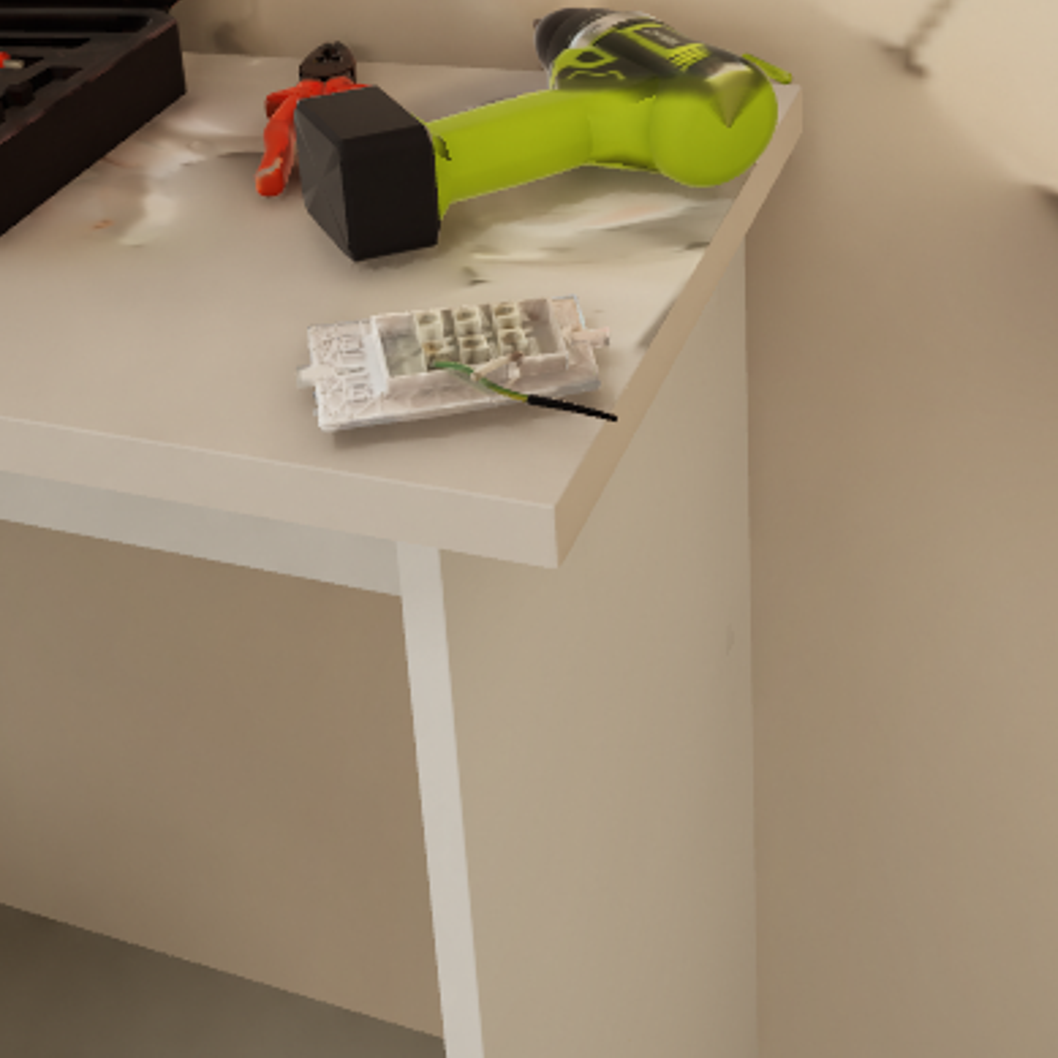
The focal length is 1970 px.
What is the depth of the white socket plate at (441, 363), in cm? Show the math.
Real size ≈ 11.3 cm
Edge pixels: (297, 369), (592, 357)
Apparent size = √((592 − 297)² + (369 − 357)²) = 295 px
Depth = focal length × real size / apparent size = 1970 × 11.3 / 295 = 75.5 cm
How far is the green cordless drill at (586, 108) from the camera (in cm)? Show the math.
Real size ≈ 23.2 cm
Edge pixels: (299, 170), (777, 67)
Apparent size = √((777 − 299)² + (170 − 67)²) = 489 px
Depth = focal length × real size / apparent size = 1970 × 23.2 / 489 = 93.5 cm
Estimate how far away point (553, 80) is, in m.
0.95
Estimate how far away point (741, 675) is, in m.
1.17
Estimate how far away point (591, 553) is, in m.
0.90
